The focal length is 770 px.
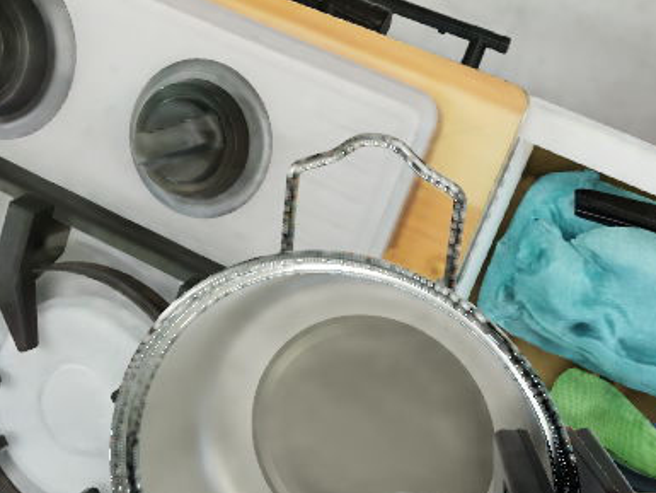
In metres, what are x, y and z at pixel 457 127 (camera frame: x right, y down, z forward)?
(0.040, -0.037, 0.236)

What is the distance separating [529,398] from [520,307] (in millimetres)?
177

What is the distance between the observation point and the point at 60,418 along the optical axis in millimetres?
279

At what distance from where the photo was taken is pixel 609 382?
31.9cm

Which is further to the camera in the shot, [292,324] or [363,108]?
[363,108]

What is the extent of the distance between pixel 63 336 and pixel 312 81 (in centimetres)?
12.4

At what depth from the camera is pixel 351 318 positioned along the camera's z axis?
0.585 ft

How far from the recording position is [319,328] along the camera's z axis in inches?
7.14

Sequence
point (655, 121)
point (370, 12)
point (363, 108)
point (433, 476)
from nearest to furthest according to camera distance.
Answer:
point (433, 476)
point (363, 108)
point (370, 12)
point (655, 121)

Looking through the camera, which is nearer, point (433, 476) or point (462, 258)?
point (433, 476)

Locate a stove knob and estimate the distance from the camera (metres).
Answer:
(4, 67), 0.254 metres

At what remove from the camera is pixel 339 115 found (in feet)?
0.764

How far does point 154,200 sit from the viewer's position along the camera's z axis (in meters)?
0.259

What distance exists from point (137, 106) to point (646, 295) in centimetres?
19.4

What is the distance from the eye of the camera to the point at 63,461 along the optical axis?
0.279 m

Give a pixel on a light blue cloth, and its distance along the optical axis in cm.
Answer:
(624, 258), 28.1 cm

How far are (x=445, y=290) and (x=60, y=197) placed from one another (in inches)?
6.63

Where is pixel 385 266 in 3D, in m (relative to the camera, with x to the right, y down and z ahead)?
(0.011, 0.004, 0.142)

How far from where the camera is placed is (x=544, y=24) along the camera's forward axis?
754mm
